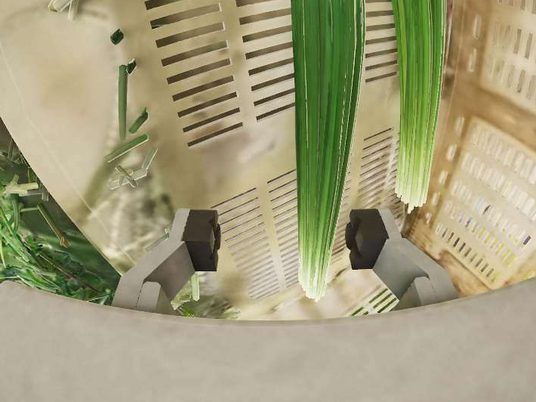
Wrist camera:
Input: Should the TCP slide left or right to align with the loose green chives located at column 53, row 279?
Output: left
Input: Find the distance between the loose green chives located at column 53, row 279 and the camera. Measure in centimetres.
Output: 21.1cm
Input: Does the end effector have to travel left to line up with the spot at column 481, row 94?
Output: nope
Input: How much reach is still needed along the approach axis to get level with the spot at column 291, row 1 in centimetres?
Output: 9.6cm
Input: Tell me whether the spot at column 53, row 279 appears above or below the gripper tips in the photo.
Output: below
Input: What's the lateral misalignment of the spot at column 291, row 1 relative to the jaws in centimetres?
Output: 0.8cm right
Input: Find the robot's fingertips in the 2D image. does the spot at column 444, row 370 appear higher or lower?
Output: lower
